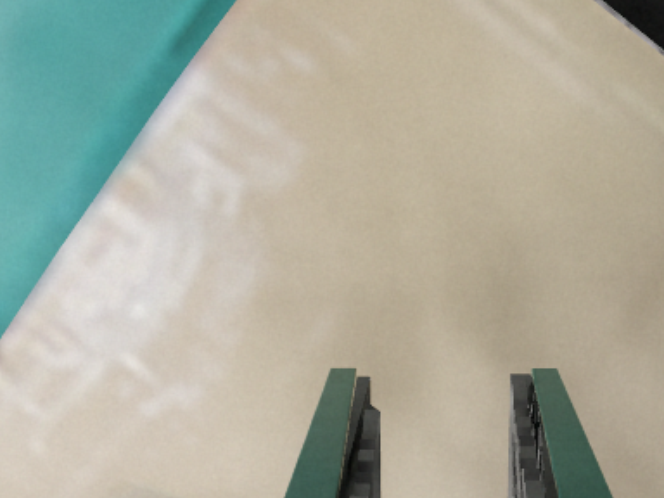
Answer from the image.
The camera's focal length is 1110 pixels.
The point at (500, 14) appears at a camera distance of 17.9 cm.
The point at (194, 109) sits 18.8 cm from the camera.
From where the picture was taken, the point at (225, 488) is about 20.7 cm away.
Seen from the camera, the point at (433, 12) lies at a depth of 18.0 cm.
